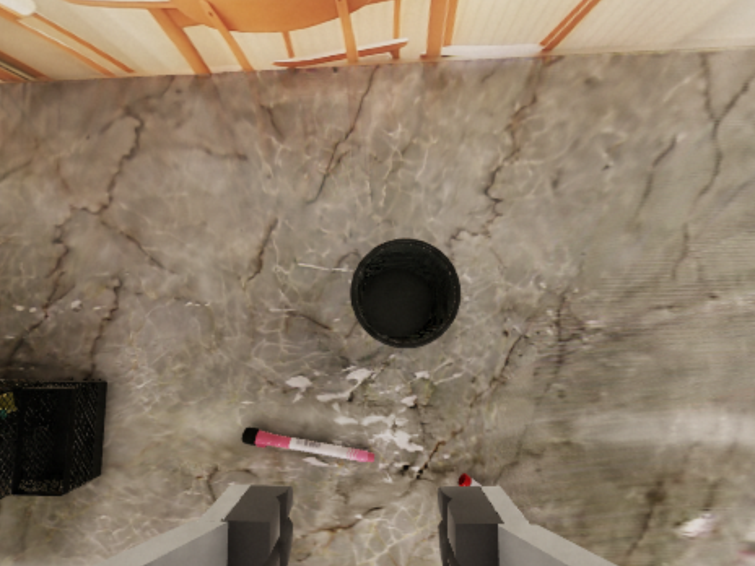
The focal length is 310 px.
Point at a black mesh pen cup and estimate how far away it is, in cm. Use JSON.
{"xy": [405, 288], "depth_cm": 34.7}
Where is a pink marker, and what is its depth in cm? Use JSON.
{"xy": [327, 451], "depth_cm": 32.5}
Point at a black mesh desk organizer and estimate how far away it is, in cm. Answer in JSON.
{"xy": [57, 413], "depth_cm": 34.0}
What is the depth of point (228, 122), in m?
0.368
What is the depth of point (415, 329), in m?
0.344
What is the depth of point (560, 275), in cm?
34.8
